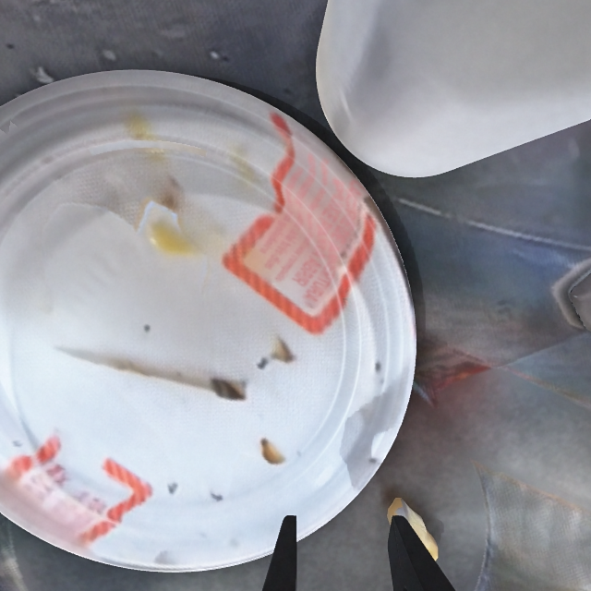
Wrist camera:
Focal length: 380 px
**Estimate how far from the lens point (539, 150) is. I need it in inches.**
It's roughly 5.2 inches from the lens.

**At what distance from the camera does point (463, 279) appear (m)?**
0.137 meters, roughly.

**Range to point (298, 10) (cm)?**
About 12.1 centimeters.

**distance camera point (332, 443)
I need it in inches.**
I'd say 5.4 inches.

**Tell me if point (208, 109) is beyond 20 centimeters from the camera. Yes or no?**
no

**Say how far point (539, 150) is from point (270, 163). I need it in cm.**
That's roughly 9.4 centimeters.

